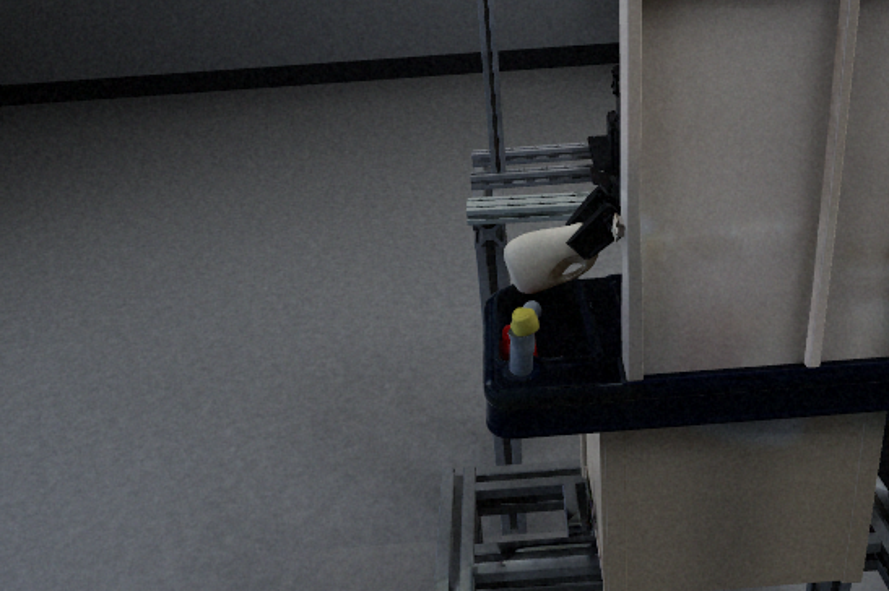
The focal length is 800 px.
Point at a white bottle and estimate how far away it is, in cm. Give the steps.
Position in the image: (530, 255)
Opposite edges: (541, 230), (561, 283)
Apparent span = sqrt((561 - 541)^2 + (283 - 230)^2) = 57 px
Actual span: about 5.5 cm
Distance = focal length * actual span / apparent span = 800 * 5.5 / 57 = 77.2 cm
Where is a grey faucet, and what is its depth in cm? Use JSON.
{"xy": [524, 317], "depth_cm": 62.8}
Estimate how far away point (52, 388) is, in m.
1.613
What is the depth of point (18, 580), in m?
1.165
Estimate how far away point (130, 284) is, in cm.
201.7
